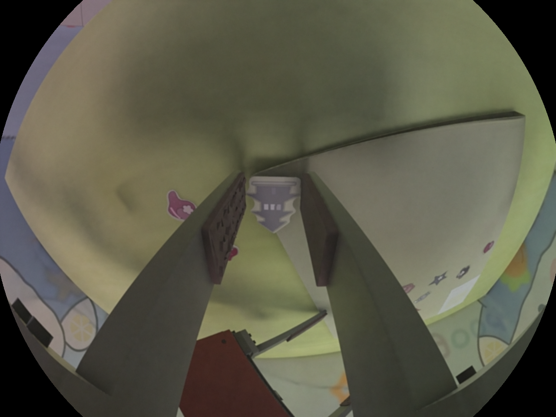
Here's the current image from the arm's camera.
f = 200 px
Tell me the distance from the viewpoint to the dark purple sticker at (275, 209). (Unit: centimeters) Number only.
10.1

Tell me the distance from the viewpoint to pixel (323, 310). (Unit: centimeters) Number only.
20.2

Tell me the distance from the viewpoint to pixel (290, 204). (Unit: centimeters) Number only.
10.0

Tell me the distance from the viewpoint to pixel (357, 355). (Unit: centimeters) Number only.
2.6

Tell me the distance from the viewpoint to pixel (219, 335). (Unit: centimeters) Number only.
14.5

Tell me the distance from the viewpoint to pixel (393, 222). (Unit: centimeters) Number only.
12.4

